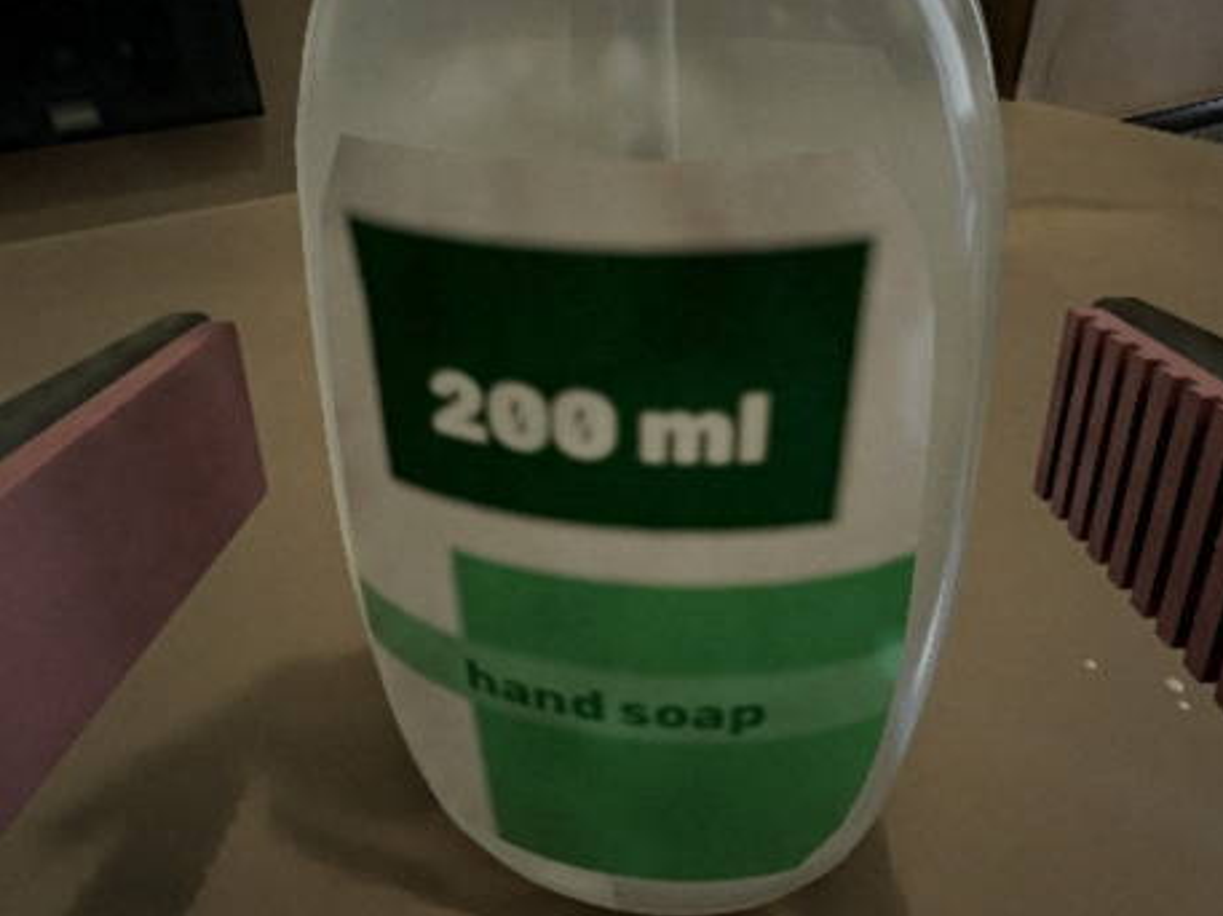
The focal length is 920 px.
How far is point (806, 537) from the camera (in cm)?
7.7
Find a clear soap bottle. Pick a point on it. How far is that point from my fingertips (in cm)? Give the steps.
Where the fingertips would meet: pixel (641, 360), depth: about 10.6 cm
Clear soap bottle: pixel (691, 352), depth: about 6.8 cm
Forward = object depth - fingertip depth = 6.8 - 10.6 = -3.8 cm
Right of the fingertips: about 0.2 cm
Down from the fingertips: about 0.3 cm
Straight-line distance = sqrt(forward^2 + right^2 + down^2) = sqrt((-3.8)^2 + 0.2^2 + 0.3^2) = 3.8 cm
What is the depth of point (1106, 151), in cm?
38.2
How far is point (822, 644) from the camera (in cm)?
8.3
